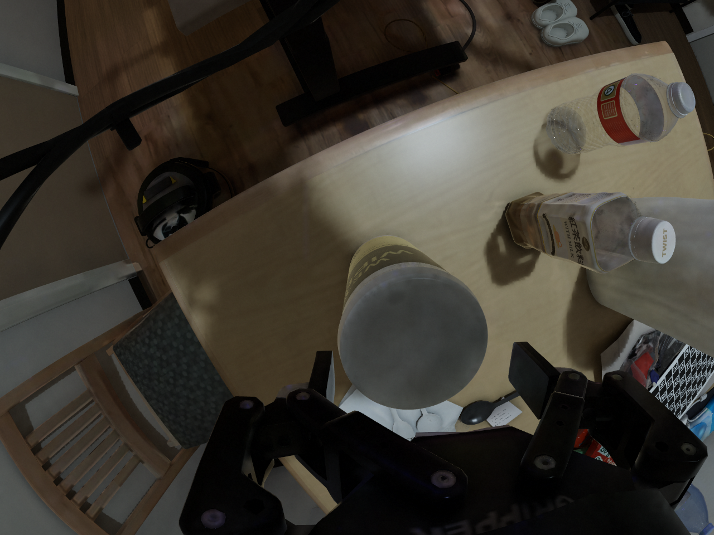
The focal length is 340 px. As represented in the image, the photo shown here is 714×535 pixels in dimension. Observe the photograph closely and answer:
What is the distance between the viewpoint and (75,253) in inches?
34.24

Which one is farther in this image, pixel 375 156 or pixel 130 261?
pixel 130 261

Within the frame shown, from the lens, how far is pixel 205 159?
109.1 cm

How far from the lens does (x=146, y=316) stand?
70.4cm

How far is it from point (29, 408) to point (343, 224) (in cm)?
91.9

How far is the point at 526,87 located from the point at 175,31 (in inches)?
53.47

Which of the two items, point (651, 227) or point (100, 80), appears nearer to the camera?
point (651, 227)

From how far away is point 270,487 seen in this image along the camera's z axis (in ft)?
3.756

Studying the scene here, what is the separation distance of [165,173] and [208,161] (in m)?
0.239

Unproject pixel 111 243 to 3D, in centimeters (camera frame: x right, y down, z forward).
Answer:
(-97.0, -9.4, 108.1)

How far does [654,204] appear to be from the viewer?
10.81 inches

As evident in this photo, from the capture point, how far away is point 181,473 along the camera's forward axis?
0.913 meters

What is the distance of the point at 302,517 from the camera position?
0.930 metres

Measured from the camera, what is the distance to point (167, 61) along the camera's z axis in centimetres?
101.0

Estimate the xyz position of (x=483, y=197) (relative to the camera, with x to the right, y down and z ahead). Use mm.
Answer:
(147, -82, 367)

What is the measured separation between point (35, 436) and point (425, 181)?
0.975 meters

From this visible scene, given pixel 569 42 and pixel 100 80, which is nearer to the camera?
pixel 569 42
